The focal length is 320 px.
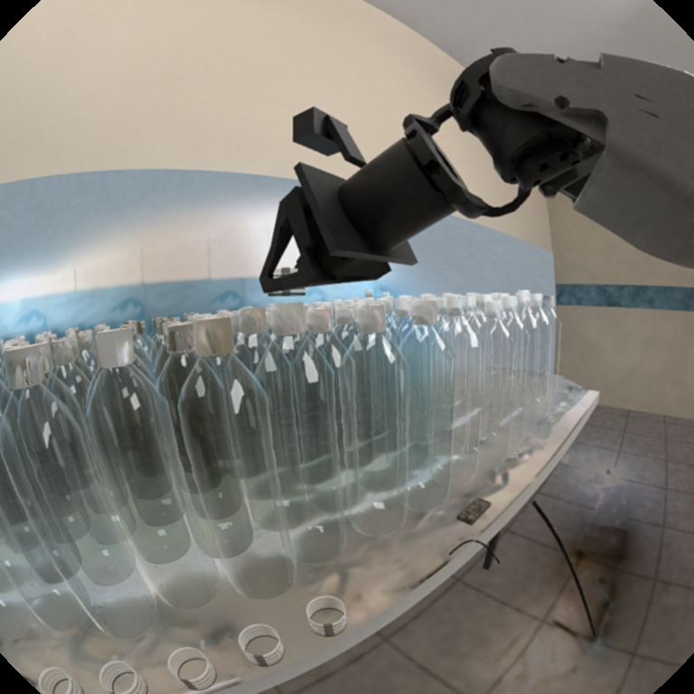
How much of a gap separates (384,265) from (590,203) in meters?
0.151

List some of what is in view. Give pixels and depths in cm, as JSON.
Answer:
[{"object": "water bottle", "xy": [133, 486], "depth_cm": 17.4}, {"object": "white ring", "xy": [178, 657], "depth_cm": 13.6}]

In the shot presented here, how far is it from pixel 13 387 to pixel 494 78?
320 millimetres

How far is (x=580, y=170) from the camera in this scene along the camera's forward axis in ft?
0.464

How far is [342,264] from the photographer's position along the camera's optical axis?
0.188 m

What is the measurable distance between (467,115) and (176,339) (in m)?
0.275

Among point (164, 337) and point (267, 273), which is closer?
point (267, 273)

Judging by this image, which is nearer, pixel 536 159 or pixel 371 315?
pixel 536 159

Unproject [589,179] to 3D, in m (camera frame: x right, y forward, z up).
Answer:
(0.126, 0.115, 0.087)

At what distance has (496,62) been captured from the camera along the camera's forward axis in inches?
3.73

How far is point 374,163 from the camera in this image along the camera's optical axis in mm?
167

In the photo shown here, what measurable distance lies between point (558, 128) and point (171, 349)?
0.318 metres

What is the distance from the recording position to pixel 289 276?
0.214 meters

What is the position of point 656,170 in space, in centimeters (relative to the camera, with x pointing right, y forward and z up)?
(12.8, 7.2, 7.3)

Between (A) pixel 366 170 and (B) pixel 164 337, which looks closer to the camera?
(A) pixel 366 170

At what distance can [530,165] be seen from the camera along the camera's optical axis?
0.124m

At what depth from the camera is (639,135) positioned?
71mm

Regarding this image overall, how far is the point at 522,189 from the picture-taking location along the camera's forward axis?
14.2 centimetres
